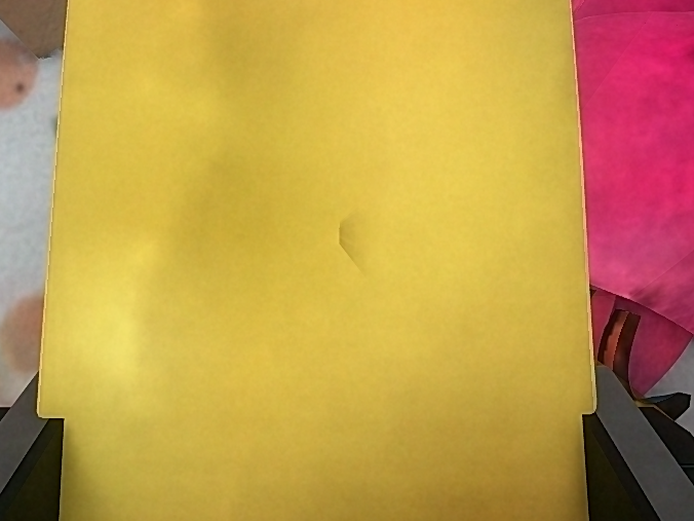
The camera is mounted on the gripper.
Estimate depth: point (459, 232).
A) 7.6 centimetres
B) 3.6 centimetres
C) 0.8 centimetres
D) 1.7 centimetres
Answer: A
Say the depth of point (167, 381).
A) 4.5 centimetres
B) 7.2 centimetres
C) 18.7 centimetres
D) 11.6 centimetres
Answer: B
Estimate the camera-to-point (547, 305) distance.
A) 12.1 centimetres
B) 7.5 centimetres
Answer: B
